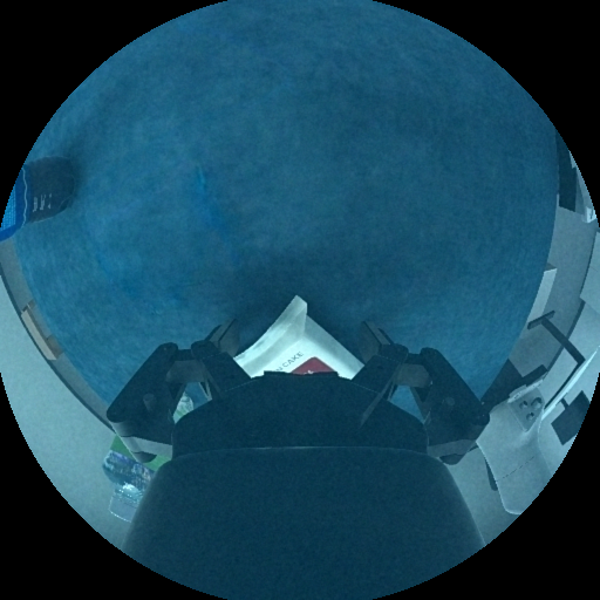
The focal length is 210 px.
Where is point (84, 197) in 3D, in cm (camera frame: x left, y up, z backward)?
(17.4, 8.3, -9.3)

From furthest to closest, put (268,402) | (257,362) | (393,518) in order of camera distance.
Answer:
(257,362) > (268,402) > (393,518)

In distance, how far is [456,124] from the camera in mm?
76

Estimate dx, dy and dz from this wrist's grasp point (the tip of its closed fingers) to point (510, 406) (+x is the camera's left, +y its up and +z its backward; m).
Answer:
(-0.392, -0.176, -0.067)

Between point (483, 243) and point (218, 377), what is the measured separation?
0.191 m

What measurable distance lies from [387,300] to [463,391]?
8.9 cm

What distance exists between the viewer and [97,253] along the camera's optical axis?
0.390 ft

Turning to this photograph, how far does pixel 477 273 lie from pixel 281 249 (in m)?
0.156

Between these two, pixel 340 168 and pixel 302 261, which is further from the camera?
pixel 302 261

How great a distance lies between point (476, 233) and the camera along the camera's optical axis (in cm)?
11.4

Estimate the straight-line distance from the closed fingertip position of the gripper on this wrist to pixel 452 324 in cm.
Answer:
13.8

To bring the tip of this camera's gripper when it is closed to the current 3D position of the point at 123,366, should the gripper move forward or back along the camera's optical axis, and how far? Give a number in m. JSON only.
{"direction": "forward", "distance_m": 0.039}

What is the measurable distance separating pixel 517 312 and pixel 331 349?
230 millimetres

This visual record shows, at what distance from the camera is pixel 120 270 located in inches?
5.03

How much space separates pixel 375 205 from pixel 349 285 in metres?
0.054

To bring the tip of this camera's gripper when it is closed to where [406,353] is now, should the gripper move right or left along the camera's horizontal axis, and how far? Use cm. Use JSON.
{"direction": "right", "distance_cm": 5.4}

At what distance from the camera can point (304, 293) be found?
0.459 feet

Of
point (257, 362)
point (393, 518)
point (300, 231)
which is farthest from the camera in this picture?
point (257, 362)

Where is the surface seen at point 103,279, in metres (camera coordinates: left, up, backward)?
(0.174, 0.018, -0.131)

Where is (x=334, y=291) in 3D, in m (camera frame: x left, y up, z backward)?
(-0.023, 0.006, -0.139)

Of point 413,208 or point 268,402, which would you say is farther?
point 413,208

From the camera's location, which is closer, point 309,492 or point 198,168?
point 309,492

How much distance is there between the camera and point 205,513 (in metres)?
0.014

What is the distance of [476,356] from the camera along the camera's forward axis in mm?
182

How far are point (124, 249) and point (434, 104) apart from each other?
0.235 m

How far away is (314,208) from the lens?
11.2 centimetres

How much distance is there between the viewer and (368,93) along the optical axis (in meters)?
0.074
